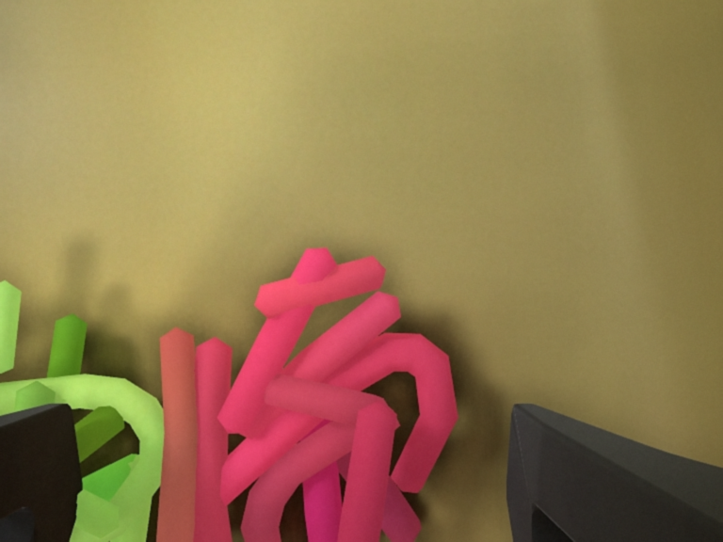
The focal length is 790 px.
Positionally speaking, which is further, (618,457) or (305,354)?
(305,354)

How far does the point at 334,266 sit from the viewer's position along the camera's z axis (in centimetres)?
10.5

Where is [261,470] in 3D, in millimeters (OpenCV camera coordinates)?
(-14, 27, 109)

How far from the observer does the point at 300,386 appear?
10.5cm

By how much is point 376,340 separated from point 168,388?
0.029 meters

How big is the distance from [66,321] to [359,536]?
0.052m

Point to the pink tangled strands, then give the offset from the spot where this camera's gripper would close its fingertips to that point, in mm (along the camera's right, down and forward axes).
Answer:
(198,415), offset (-13, -4, 4)

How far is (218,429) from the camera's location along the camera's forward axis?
0.108 meters

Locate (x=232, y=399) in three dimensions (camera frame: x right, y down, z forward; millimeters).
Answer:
(-17, 17, 105)

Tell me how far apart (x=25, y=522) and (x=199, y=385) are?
0.090 feet

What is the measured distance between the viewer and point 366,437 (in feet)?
0.322

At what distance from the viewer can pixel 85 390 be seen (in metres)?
0.108

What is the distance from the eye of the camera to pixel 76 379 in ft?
0.356

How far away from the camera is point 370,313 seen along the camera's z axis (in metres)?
0.104

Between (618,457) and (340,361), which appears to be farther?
(340,361)

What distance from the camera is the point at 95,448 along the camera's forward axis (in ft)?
0.351

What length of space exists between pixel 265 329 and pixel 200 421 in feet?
0.053

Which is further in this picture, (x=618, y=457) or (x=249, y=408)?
(x=249, y=408)
